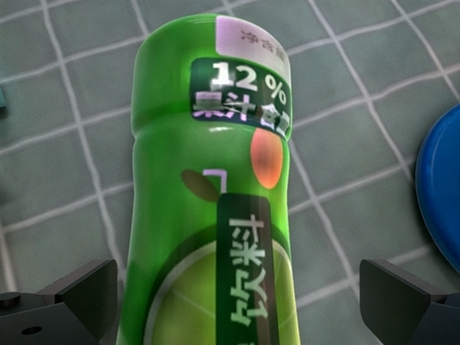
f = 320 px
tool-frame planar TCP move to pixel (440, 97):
Right by 4.3 inches / up by 3.2 inches.
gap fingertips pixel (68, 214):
3.5 inches.
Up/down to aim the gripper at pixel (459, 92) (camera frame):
Up.
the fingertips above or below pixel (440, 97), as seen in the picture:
Below.
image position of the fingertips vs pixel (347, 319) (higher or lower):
Higher.
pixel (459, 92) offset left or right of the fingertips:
Right by 4.8 inches.
